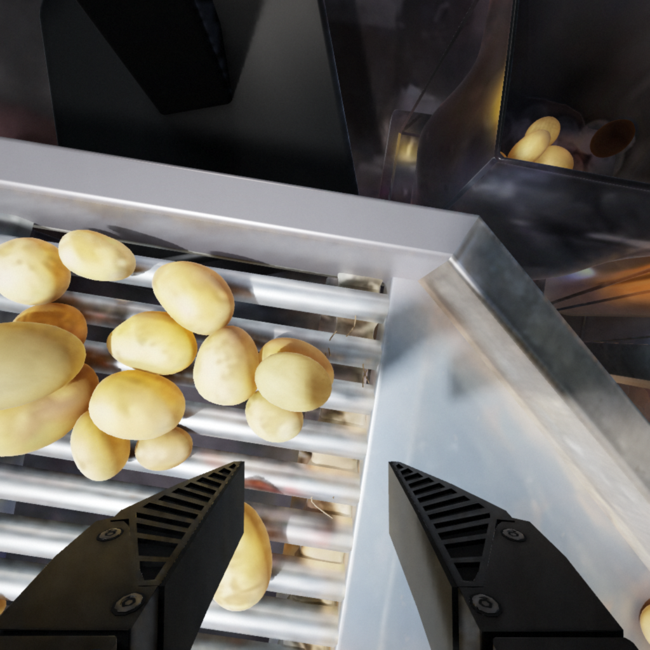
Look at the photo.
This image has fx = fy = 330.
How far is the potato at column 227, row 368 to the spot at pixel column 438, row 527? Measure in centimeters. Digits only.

13.3

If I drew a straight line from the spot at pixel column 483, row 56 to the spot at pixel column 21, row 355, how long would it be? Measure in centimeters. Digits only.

47.6

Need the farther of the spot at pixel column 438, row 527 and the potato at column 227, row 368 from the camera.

potato at column 227, row 368

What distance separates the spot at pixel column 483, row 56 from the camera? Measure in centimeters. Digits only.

35.3

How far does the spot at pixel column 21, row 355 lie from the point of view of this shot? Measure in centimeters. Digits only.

16.7

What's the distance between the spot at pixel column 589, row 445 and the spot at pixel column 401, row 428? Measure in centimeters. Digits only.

10.3

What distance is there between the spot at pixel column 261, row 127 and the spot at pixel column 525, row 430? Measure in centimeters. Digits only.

68.2

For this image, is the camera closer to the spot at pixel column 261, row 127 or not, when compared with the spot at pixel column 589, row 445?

no

